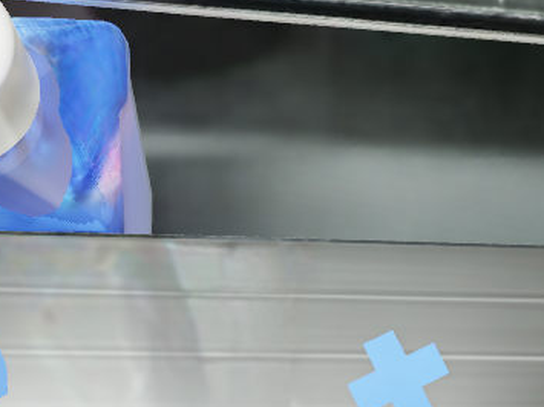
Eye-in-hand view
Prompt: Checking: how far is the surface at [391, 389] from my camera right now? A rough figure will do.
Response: Around 22 centimetres.

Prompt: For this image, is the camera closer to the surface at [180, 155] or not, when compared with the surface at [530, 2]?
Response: No.

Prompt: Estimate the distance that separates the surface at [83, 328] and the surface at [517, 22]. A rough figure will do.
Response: Around 15 centimetres.

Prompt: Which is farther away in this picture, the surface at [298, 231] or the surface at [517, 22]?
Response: The surface at [298, 231].

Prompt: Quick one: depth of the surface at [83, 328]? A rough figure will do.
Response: Around 23 centimetres.

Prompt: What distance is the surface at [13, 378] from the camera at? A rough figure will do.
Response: Around 22 centimetres.

